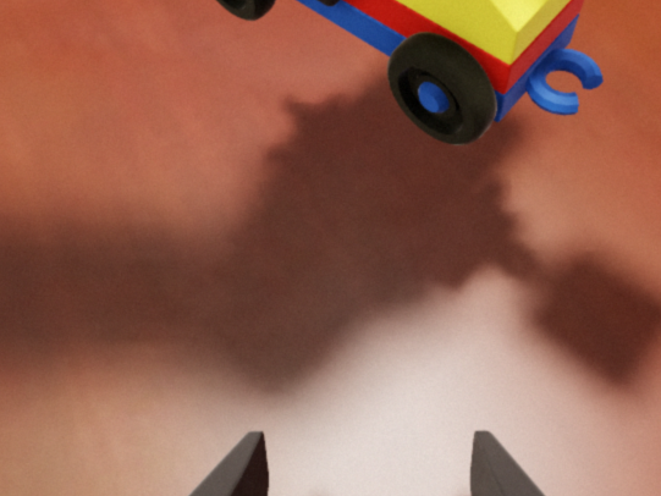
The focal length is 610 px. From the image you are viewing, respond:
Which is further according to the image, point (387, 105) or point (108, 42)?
point (108, 42)

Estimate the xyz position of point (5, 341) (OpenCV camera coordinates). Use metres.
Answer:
(-0.118, 0.034, 0.232)

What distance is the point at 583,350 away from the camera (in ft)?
0.67

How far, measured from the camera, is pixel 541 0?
0.385 feet

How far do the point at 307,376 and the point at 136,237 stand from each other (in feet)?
0.29

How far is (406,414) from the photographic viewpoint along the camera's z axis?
7.99 inches

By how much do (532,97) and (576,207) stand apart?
105 millimetres

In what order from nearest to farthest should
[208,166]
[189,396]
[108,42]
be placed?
1. [189,396]
2. [208,166]
3. [108,42]

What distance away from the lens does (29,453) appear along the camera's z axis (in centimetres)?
21.3

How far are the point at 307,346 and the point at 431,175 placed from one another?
0.08m

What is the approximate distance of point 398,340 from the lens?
21.4 centimetres

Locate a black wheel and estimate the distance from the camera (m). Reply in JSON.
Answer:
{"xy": [462, 67], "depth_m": 0.127}

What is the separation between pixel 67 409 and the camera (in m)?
0.22

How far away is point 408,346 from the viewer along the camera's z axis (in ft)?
0.70

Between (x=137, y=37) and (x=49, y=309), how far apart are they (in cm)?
13.2

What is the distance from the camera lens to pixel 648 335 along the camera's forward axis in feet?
0.67

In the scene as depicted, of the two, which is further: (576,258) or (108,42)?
(108,42)

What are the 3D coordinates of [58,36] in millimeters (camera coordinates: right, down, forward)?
(-125, -97, 294)
